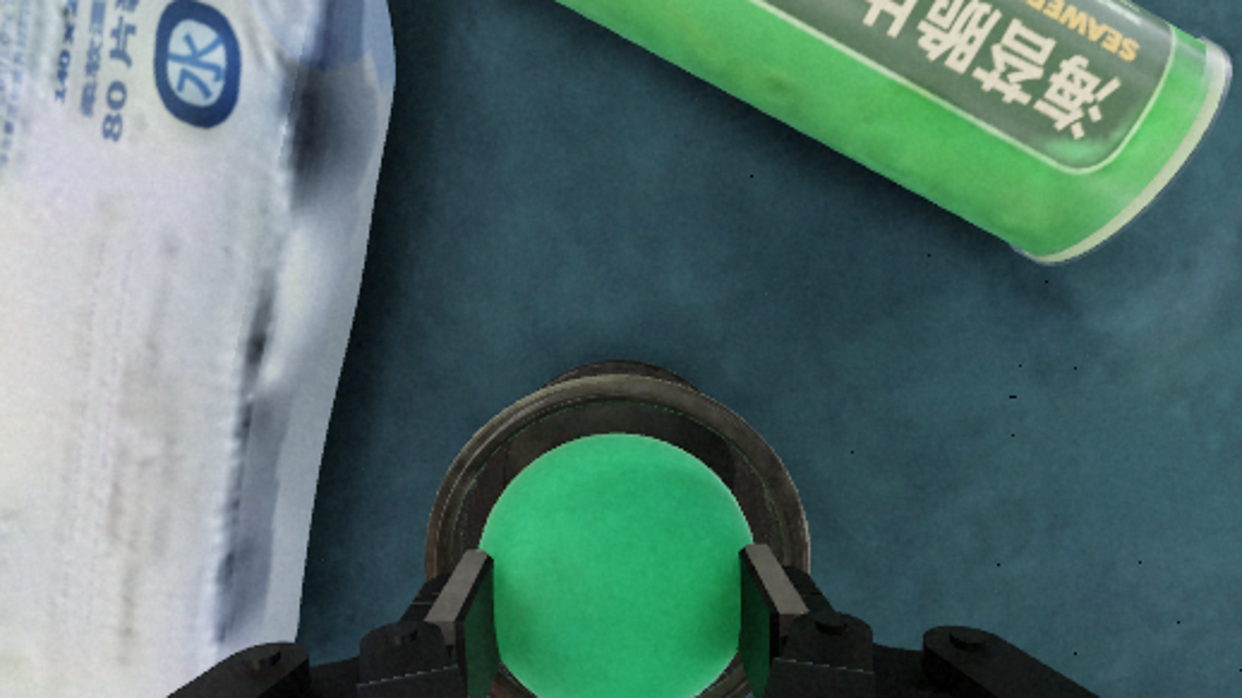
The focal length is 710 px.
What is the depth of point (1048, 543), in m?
0.257
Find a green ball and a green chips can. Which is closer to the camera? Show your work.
Green ball: pixel (634, 605), depth ≈ 13.0 cm
Green chips can: pixel (878, 3), depth ≈ 16.6 cm
Depths: 13.0 < 16.6
Closer: green ball
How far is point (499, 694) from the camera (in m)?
0.172
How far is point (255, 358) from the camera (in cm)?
17.5
